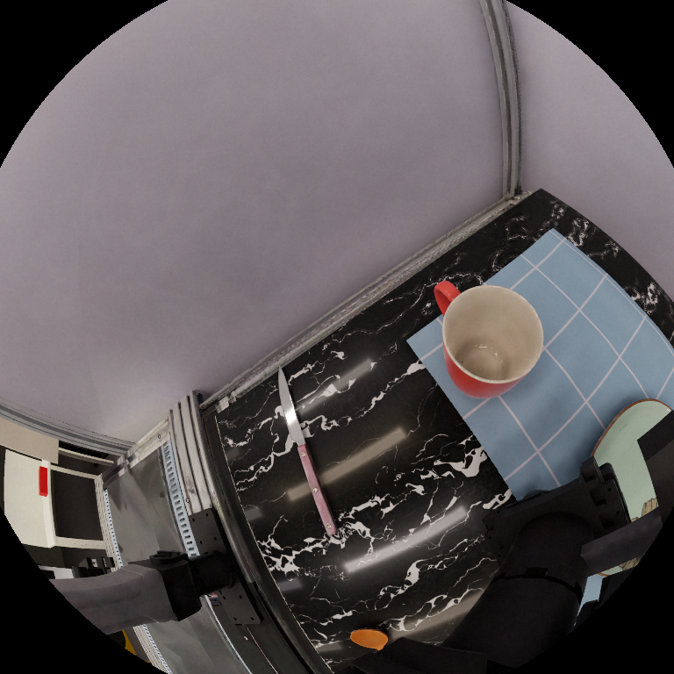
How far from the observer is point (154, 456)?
395 mm

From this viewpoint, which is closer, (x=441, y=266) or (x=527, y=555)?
(x=527, y=555)

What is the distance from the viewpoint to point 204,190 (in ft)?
0.705

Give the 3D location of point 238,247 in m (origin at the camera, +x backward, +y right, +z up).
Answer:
(-0.286, -0.119, 0.108)

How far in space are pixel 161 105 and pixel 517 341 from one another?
40.0 centimetres

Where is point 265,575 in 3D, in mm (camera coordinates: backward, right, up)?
(-242, -99, -330)

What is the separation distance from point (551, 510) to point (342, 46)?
1.374ft

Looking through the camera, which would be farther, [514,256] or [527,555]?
[514,256]

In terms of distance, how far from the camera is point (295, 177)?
251mm

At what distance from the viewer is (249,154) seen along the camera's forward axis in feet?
0.684

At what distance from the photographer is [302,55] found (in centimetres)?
14.2

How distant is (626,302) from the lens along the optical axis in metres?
0.185

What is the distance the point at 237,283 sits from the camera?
0.322 metres

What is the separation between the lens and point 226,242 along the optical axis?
273 mm

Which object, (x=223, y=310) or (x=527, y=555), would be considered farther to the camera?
(x=223, y=310)

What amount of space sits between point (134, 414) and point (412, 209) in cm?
63.3

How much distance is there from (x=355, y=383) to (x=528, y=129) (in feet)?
1.666
